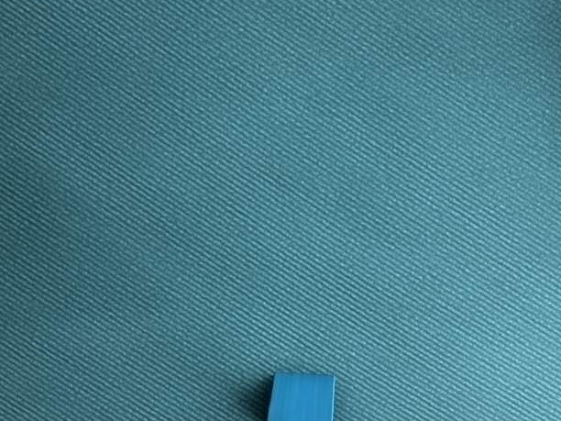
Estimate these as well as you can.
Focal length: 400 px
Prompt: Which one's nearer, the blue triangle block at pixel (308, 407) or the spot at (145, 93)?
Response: blue triangle block at pixel (308, 407)

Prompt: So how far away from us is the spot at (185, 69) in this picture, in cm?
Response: 19

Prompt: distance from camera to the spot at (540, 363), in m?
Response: 0.16

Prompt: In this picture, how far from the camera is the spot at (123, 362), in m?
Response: 0.19

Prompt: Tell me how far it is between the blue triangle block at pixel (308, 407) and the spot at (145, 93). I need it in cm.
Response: 15

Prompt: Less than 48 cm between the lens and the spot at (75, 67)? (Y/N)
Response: Y

